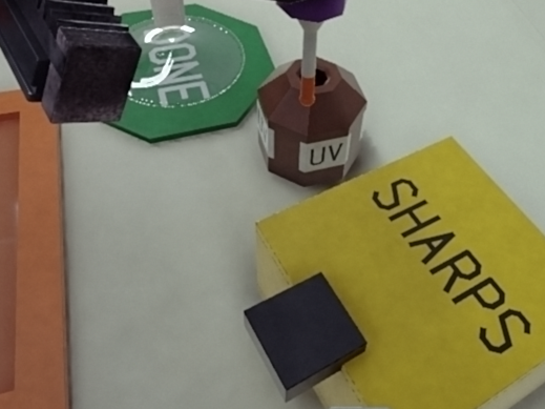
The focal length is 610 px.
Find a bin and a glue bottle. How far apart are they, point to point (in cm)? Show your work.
Bin: at (427, 307), depth ~ 18.6 cm
Glue bottle: at (338, 95), depth ~ 25.0 cm
Gap across the image ~ 7.5 cm
Depth gap = 25.0 - 18.6 = 6.4 cm
Total distance = sqrt(gap across the image**2 + depth gap**2) = sqrt(7.5**2 + 6.4**2) = 9.9 cm
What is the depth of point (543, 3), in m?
0.390
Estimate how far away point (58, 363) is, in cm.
20.4
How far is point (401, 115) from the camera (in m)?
0.308
